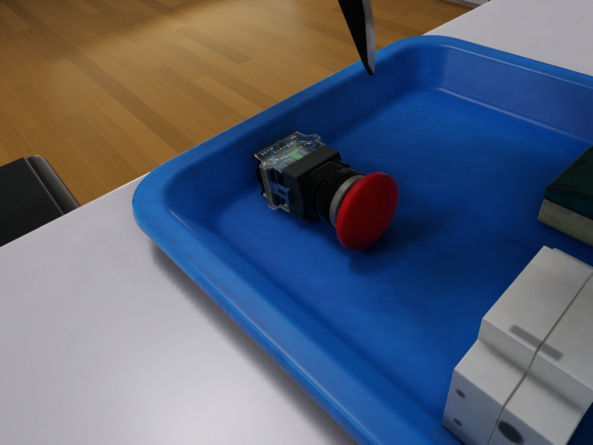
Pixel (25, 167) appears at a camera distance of 108.7 cm.
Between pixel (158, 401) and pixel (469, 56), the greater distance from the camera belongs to pixel (469, 56).
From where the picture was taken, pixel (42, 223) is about 93.7 cm away.
